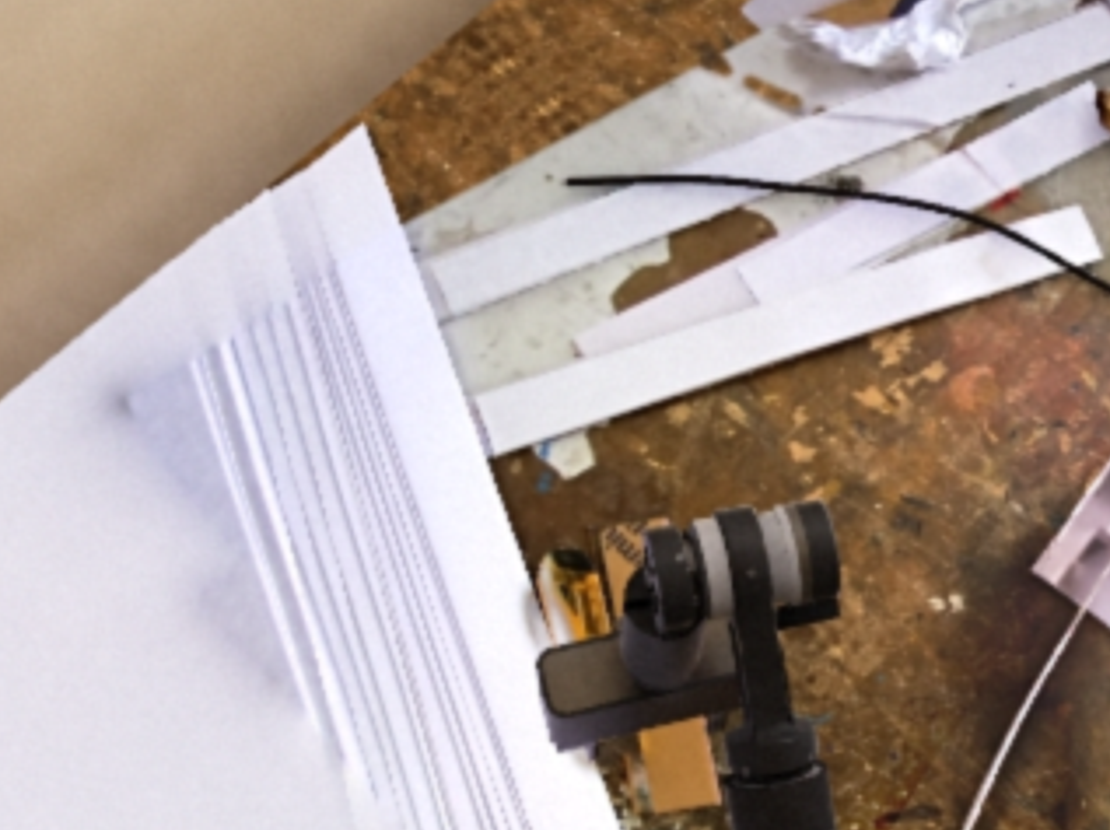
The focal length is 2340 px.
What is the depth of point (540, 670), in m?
1.410
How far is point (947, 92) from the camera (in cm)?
181.9
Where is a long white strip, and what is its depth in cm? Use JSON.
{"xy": [590, 379], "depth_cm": 171.1}
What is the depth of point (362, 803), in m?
1.584
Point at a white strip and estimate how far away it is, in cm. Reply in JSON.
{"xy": [880, 110], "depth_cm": 180.7}
